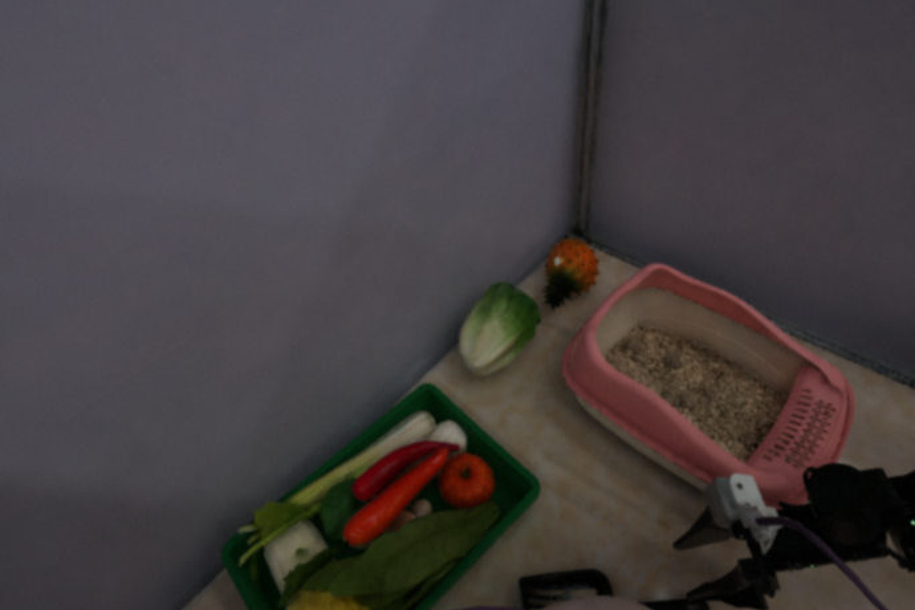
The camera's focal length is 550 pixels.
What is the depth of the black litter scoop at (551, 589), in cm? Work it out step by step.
Actual span ~ 11.1 cm
Edge pixels: (521, 594), (608, 580)
Apparent span = sqrt((608 - 521)**2 + (594 - 580)**2) = 88 px
Depth = focal length * actual span / apparent span = 550 * 11.1 / 88 = 69.4 cm
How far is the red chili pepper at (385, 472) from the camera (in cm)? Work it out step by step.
Actual span ~ 14.0 cm
Edge pixels: (351, 491), (440, 442)
Apparent span = sqrt((440 - 351)**2 + (491 - 442)**2) = 102 px
Depth = focal length * actual span / apparent span = 550 * 14.0 / 102 = 75.5 cm
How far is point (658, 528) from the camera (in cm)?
74.9
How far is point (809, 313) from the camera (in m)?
1.00
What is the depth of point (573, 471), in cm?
82.0
